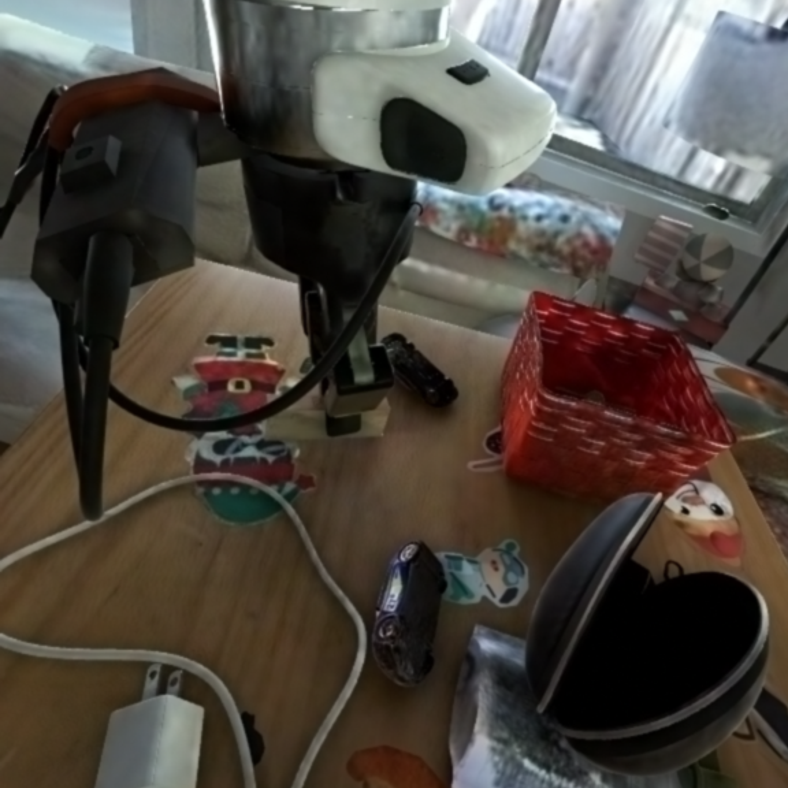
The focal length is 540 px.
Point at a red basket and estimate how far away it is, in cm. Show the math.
Pixel: (594, 448)
Endpoints: (500, 378), (730, 446)
Span in pixels = sqrt((730 - 500)**2 + (446 - 378)**2) = 240 px
True span ~ 16.5 cm
Distance from the camera = focal length * true span / span in pixels = 540 * 16.5 / 240 = 37.1 cm
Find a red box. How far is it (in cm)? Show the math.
Pixel: (661, 303)
Endpoints: (640, 284), (727, 328)
Span in pixels = sqrt((727 - 640)**2 + (328 - 284)**2) = 97 px
True span ~ 28.9 cm
Distance from the camera = focal length * true span / span in pixels = 540 * 28.9 / 97 = 160.9 cm
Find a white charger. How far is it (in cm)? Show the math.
Pixel: (134, 755)
Endpoints: (106, 734), (199, 754)
Span in pixels = sqrt((199 - 106)**2 + (754 - 734)**2) = 95 px
True span ~ 3.3 cm
Distance from the camera = focal length * true span / span in pixels = 540 * 3.3 / 95 = 18.8 cm
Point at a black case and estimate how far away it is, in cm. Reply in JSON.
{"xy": [662, 642], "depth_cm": 29.5}
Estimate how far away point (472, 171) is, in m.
0.178
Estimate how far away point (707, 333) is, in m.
1.681
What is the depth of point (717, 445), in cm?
33.4
